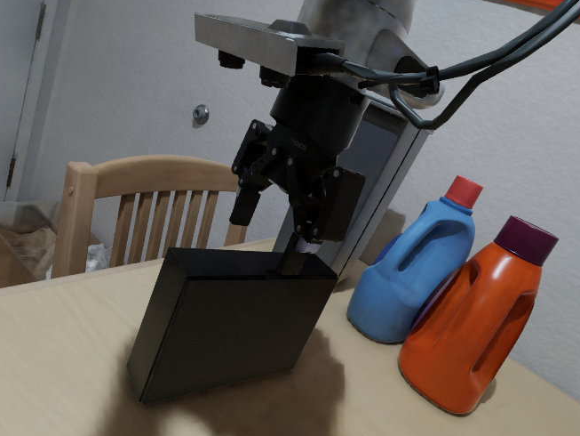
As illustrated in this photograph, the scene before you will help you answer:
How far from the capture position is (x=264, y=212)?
1.15 m

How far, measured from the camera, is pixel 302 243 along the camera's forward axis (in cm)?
30.7

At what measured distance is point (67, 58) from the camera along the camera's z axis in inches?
64.14

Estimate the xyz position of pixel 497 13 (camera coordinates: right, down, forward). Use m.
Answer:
(0.450, -0.441, 0.795)

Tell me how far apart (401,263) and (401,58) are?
1.335ft

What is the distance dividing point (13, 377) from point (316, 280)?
0.29 m

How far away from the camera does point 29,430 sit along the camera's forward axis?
0.998 ft

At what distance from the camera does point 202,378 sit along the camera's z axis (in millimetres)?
389

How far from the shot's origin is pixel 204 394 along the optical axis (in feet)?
1.31

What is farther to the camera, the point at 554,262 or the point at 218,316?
the point at 554,262

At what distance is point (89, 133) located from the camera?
158.4 centimetres

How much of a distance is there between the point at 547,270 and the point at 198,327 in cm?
76.0

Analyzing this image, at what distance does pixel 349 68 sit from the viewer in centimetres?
18.8

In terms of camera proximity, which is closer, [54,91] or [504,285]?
[504,285]

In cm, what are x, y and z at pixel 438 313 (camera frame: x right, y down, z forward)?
(23.4, 15.0, 58.2)

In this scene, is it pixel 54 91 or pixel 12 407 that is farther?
pixel 54 91

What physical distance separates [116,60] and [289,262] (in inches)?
57.85
